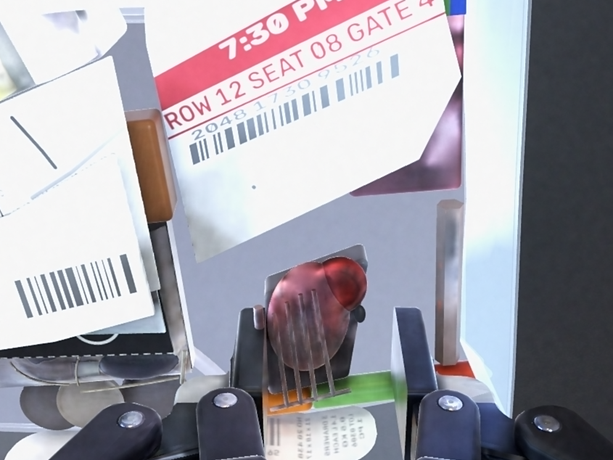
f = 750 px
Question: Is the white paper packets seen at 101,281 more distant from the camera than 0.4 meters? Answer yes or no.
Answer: no

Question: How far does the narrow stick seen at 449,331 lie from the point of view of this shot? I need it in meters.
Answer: 0.199 meters

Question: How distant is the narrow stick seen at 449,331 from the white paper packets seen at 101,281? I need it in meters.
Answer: 0.090 meters

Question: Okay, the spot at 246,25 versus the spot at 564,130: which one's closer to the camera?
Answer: the spot at 246,25

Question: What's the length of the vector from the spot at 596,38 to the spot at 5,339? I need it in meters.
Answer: 0.233 meters

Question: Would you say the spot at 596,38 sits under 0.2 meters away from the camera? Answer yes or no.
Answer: no

